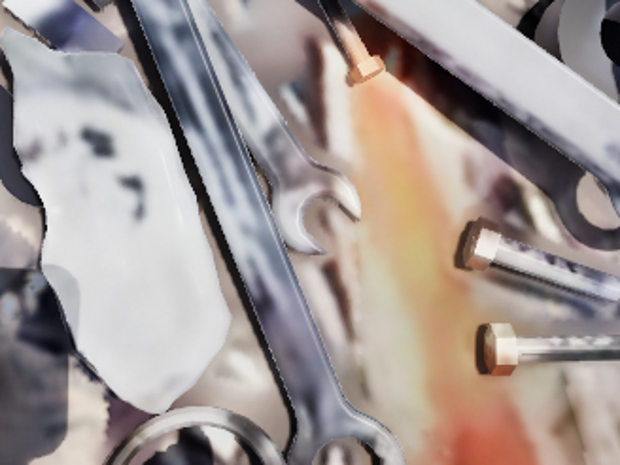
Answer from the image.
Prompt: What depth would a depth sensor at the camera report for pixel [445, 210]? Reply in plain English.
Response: Looking through the camera, pixel [445, 210] is about 261 mm away.

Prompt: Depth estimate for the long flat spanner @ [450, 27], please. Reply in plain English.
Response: The distance from the camera to the long flat spanner @ [450, 27] comes out to 240 mm.

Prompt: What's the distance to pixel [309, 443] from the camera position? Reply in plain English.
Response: From the look of it, pixel [309, 443] is 250 mm from the camera.

